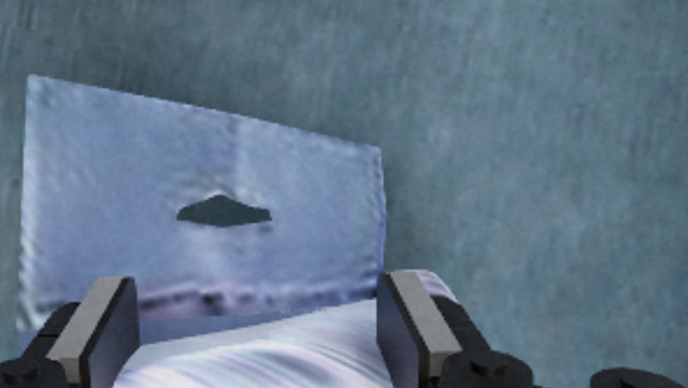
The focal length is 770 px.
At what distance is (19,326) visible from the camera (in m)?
0.14

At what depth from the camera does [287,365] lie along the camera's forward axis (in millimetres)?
139

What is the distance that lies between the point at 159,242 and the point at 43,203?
26 mm

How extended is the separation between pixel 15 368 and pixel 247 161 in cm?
8.9

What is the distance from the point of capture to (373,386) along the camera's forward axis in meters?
0.14

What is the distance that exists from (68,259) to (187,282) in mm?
26

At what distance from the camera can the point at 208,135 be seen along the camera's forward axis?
18.0 centimetres

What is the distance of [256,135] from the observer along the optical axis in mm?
186

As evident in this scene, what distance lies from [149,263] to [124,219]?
1.1 cm

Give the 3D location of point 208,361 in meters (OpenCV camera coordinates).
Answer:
(-0.025, 0.030, 0.138)

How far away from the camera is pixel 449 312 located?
142 mm

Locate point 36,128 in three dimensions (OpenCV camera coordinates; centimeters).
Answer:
(-6.7, -1.4, 16.0)

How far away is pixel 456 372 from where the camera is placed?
109mm

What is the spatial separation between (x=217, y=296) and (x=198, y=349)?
0.070 ft

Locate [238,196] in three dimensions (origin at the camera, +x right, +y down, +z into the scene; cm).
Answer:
(-2.5, 0.0, 17.7)

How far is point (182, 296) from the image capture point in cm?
16.1

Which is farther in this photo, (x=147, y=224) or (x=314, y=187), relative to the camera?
(x=314, y=187)

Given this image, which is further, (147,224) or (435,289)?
(435,289)

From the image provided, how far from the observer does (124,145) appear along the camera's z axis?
168 millimetres
